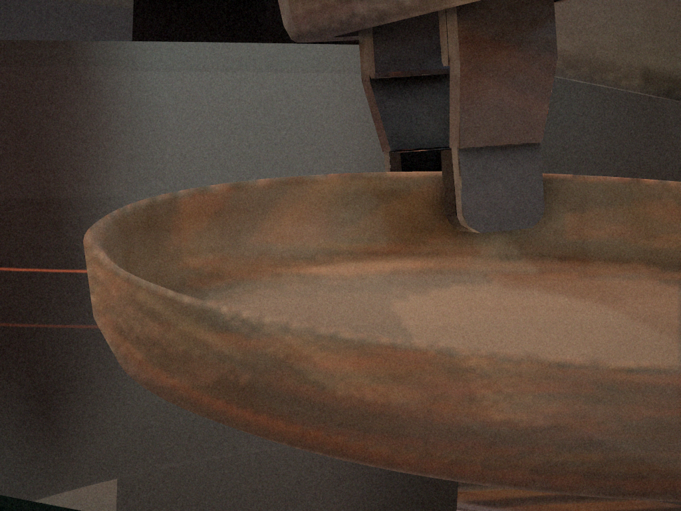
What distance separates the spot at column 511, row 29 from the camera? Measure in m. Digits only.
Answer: 0.520
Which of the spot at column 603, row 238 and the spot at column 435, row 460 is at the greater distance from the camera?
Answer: spot at column 603, row 238
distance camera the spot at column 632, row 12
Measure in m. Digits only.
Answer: 0.892
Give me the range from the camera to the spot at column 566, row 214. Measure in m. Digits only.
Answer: 0.560
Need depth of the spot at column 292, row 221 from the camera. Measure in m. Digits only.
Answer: 0.537
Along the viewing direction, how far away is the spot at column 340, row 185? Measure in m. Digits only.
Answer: 0.545
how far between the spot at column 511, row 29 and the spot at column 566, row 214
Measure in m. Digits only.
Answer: 0.056
